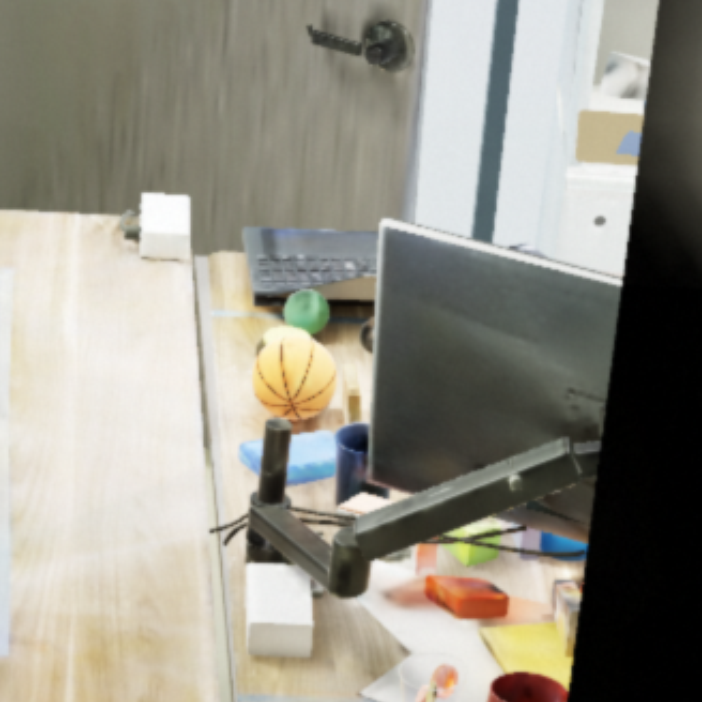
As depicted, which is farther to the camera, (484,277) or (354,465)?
(354,465)

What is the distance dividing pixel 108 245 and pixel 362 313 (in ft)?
1.291

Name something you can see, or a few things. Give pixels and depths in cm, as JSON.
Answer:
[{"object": "clear cup", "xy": [426, 700], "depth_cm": 384.0}, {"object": "white box", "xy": [290, 621], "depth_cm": 404.1}, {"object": "red pack", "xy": [478, 604], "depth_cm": 415.8}, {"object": "orange toy basketball", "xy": [298, 371], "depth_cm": 453.4}]

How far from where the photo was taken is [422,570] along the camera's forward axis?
4.245 m

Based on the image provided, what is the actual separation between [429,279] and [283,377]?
563mm

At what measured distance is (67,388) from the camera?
4542mm

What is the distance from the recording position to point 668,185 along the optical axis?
3.427 metres

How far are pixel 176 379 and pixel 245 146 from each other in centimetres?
137.6

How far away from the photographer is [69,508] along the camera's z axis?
13.940 feet

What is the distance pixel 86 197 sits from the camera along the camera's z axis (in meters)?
6.140

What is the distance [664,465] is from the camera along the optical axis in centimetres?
357.9

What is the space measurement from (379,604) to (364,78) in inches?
67.99

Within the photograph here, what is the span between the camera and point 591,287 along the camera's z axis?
3.939 metres

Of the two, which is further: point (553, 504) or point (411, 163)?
point (411, 163)

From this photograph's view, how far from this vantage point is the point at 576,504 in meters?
4.068

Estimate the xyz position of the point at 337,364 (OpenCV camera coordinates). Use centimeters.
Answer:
(-2.0, 2.0, 477.3)

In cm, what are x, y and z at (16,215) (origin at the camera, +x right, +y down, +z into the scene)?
(-50.4, -20.5, 503.2)

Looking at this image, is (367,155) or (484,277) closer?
(484,277)
